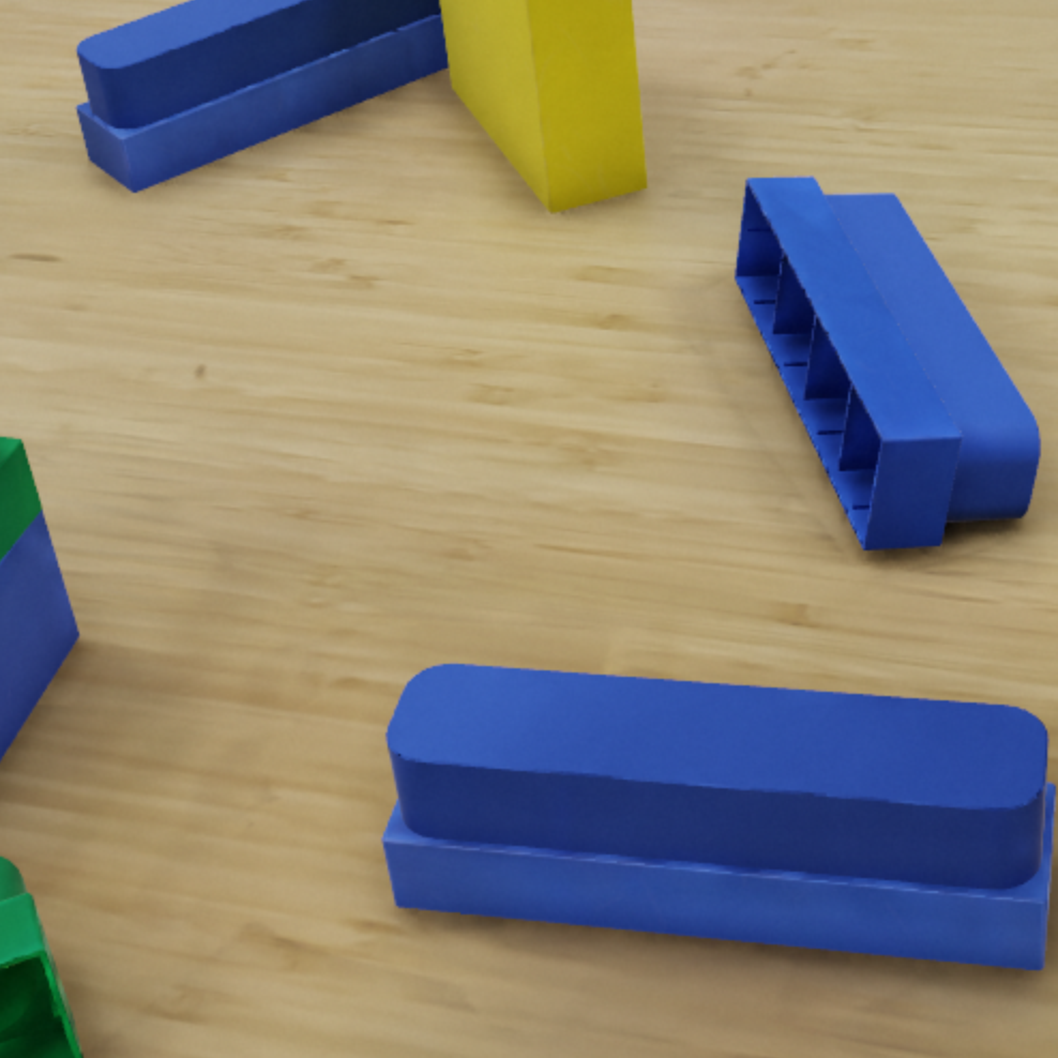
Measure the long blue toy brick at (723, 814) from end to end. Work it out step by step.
Actual span ≈ 12.2 cm
Opposite edges: (396, 789), (1053, 840)
Span in the image = √((1053 - 396)² + (840 - 789)²) = 659 px
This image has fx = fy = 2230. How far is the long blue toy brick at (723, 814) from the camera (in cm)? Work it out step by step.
Depth = focal length · actual span / span in the image = 2230 · 12.2 / 659 = 41.3 cm
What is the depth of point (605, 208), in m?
0.66
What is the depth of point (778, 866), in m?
0.41
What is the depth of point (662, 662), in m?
0.49
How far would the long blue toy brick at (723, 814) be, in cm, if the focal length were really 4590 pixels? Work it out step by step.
Depth = focal length · actual span / span in the image = 4590 · 12.2 / 659 = 85.0 cm
